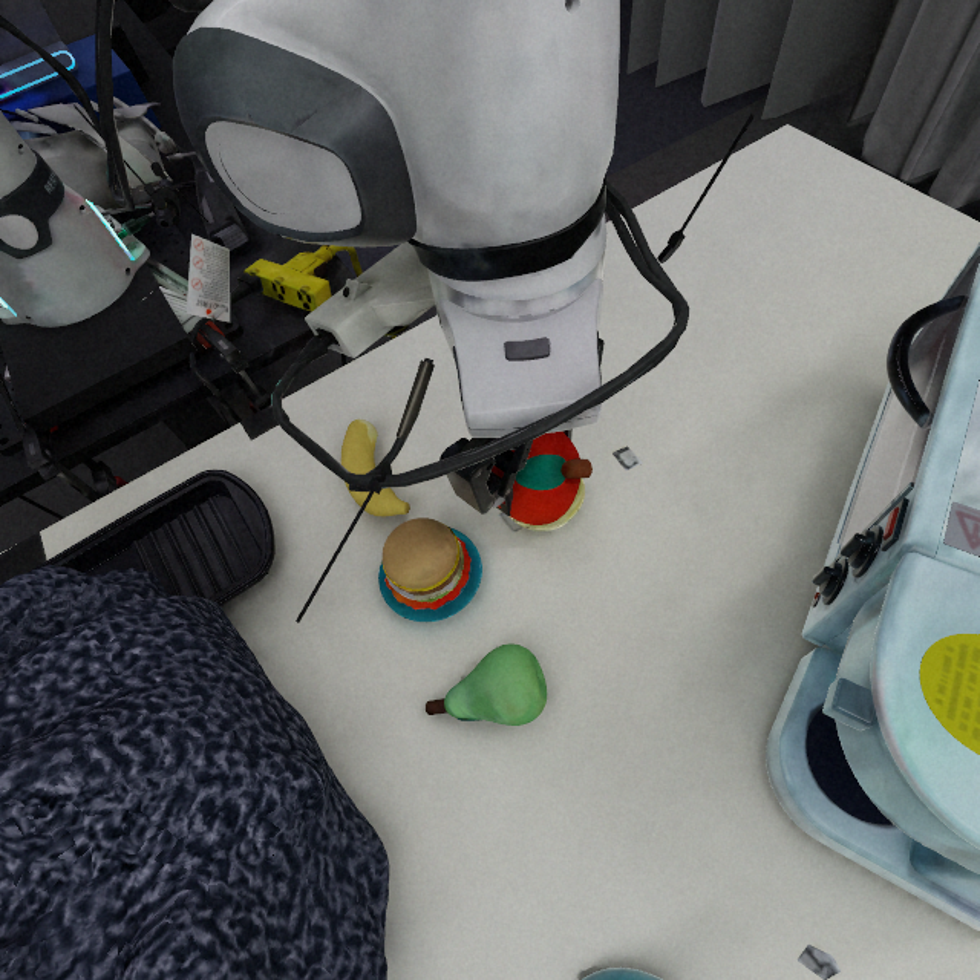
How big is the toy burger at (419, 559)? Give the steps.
Physical span ≈ 8.2 cm
Edge pixels: (392, 532), (456, 597)
Span in the image = √((456 − 392)² + (597 − 532)²) = 91 px
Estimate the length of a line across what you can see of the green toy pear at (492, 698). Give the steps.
Physical span ≈ 5.3 cm
Edge pixels: (471, 672), (514, 725)
Span in the image = √((514 − 471)² + (725 − 672)²) = 68 px
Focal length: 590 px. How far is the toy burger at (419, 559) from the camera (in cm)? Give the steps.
Depth = focal length × physical span / span in the image = 590 × 8.2 / 91 = 53.2 cm
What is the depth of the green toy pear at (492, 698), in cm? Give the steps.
Depth = focal length × physical span / span in the image = 590 × 5.3 / 68 = 46.0 cm
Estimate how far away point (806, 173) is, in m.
0.815
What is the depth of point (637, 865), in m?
0.438
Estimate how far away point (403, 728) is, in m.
0.505
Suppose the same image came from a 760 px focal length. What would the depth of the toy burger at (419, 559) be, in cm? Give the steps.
Depth = focal length × physical span / span in the image = 760 × 8.2 / 91 = 68.5 cm
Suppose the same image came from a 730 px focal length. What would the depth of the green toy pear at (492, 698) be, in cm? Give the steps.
Depth = focal length × physical span / span in the image = 730 × 5.3 / 68 = 56.9 cm
